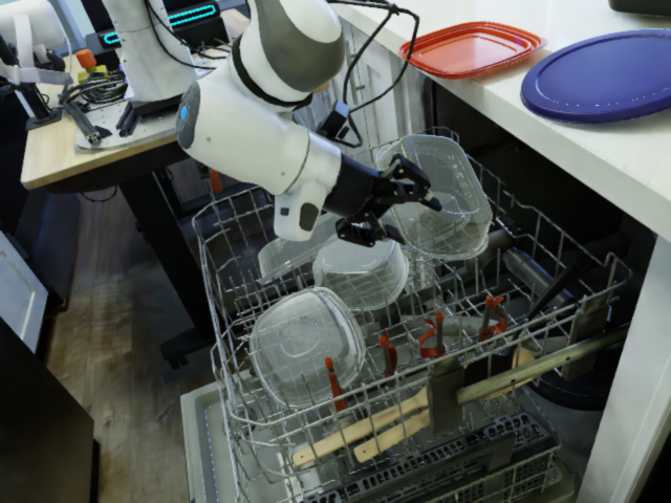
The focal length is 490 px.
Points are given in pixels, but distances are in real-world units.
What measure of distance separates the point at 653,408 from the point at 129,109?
3.605 ft

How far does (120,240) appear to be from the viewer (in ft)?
7.19

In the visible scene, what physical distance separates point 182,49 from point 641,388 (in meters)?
1.04

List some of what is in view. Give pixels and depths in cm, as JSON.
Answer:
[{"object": "dish rack", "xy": [437, 383], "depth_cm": 61.1}, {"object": "cutlery basket", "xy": [462, 473], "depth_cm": 78.0}, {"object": "blue round lid", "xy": [598, 86], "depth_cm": 53.0}, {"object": "red lid", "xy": [480, 52], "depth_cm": 69.5}]

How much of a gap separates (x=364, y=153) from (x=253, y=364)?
2.576ft

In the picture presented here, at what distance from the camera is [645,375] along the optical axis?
0.57 metres

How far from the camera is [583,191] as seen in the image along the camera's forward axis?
126.5 centimetres

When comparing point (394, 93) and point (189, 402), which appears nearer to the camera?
point (394, 93)

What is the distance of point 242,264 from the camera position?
6.273 ft

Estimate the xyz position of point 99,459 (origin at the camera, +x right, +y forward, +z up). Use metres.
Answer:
(-0.655, 1.372, -0.577)

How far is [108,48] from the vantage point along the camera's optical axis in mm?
1370

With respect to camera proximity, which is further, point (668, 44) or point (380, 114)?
point (380, 114)

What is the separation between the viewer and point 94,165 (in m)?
1.02

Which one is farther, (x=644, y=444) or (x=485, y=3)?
(x=485, y=3)

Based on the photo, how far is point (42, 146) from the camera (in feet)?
3.65

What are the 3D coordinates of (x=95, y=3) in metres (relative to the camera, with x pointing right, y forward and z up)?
(-0.638, 1.317, 0.660)

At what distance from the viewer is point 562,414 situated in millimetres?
1085

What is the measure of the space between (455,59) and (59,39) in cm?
100.4
